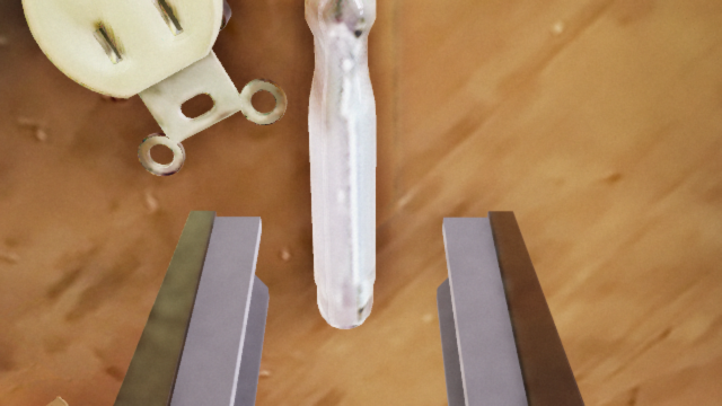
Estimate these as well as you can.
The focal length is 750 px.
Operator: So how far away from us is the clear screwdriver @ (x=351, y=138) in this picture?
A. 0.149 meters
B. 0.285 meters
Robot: A.
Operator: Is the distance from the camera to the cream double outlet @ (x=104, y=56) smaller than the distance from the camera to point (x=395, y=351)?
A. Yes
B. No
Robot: A.
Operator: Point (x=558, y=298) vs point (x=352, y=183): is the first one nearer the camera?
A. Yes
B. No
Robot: B.
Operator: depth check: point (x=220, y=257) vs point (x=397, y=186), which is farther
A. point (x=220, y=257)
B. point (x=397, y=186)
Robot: B.
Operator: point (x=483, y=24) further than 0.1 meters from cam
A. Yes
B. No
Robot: A.
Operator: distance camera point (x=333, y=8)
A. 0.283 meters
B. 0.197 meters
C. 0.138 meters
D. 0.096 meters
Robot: C.
